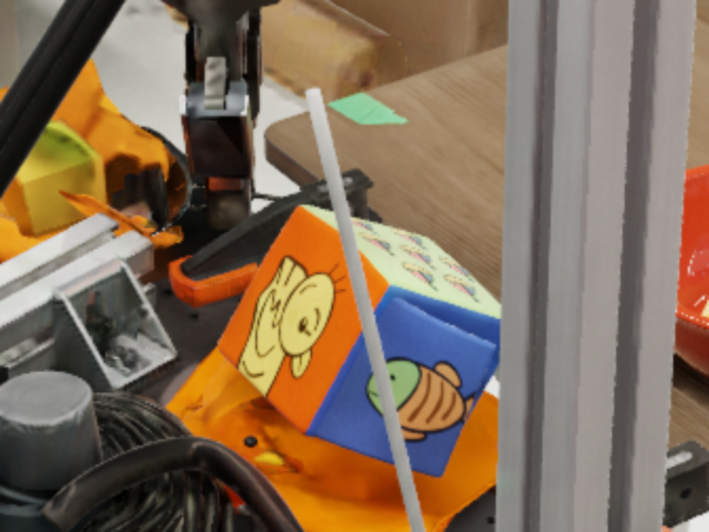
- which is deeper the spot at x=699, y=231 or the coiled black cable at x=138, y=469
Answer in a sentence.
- Checking the spot at x=699, y=231 against the coiled black cable at x=138, y=469, the farther from the camera turns out to be the spot at x=699, y=231.
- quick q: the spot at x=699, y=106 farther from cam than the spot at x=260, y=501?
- yes
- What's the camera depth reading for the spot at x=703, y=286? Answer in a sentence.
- Along the camera's viewing axis, the spot at x=703, y=286 is 1.43 m out.
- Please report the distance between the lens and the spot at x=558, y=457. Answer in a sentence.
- The distance from the camera to the spot at x=558, y=457 is 0.88 m.
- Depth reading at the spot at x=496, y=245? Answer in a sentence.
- The distance between the camera and the spot at x=496, y=245 comes out to 1.48 m.
